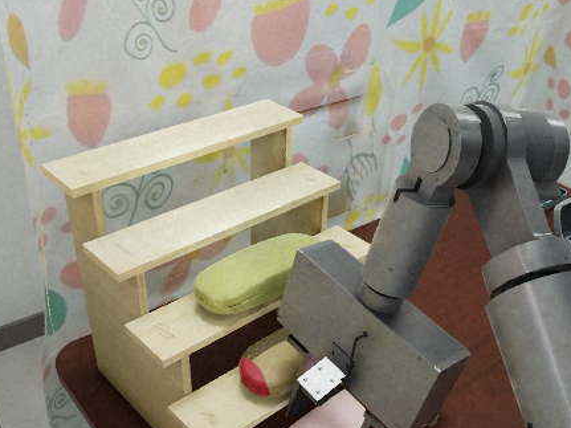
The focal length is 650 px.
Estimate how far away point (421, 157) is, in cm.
46.0
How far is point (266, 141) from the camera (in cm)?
80.0
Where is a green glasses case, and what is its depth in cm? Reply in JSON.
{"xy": [245, 281], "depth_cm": 64.2}
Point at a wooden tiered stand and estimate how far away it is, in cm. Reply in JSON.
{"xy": [130, 354], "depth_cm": 71.4}
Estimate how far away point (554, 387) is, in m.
0.379
